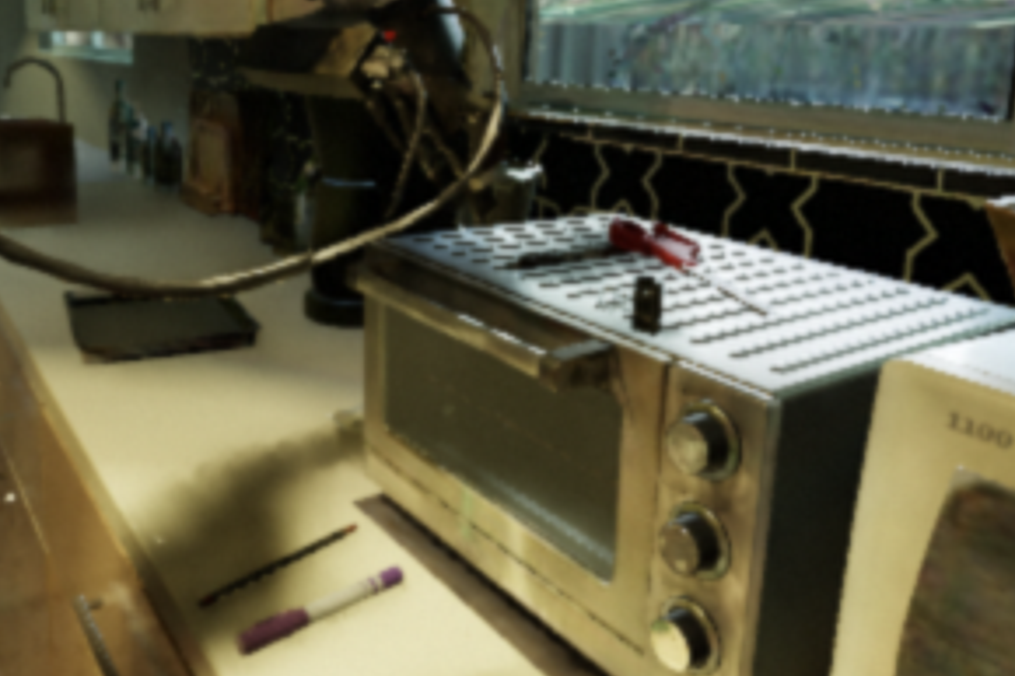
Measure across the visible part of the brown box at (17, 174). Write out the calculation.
Actual size ≈ 23.9 cm
Edge pixels: (17, 119), (17, 227)
Size in the image = 227 - 119 = 108 px
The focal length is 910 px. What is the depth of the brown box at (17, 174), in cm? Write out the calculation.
Depth = focal length × actual size / size in the image = 910 × 23.9 / 108 = 201.4 cm
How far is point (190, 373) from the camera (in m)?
1.179
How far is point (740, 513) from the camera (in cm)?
49.3
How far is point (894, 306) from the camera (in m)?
0.650
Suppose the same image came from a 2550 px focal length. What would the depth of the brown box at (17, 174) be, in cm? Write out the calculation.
Depth = focal length × actual size / size in the image = 2550 × 23.9 / 108 = 564.3 cm
